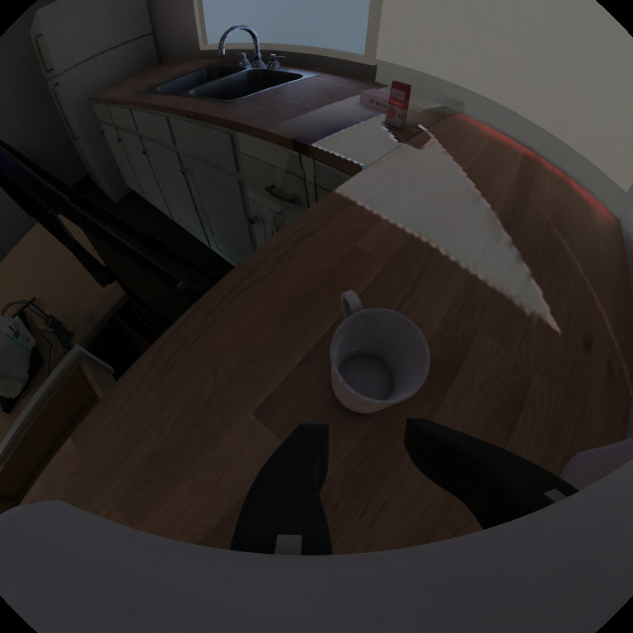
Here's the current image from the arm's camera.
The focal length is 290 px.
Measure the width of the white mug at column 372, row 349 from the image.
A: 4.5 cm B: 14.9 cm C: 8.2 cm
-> C
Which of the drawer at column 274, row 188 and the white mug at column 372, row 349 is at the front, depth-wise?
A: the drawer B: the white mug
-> B
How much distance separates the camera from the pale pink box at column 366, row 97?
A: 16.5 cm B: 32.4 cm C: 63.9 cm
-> C
